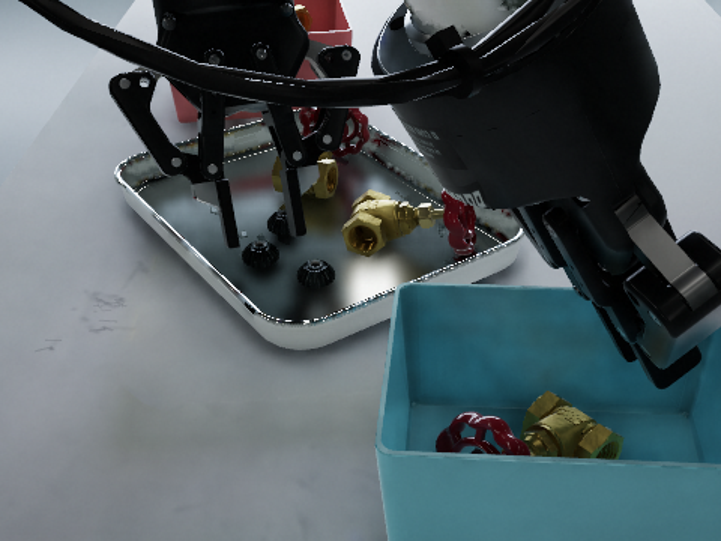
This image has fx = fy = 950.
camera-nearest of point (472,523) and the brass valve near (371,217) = point (472,523)
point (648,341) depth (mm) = 301
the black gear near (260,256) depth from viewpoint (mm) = 537
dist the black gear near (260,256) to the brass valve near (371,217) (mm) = 67
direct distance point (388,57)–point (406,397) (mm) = 190
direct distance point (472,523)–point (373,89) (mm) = 202
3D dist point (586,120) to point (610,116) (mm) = 8
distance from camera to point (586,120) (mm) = 251
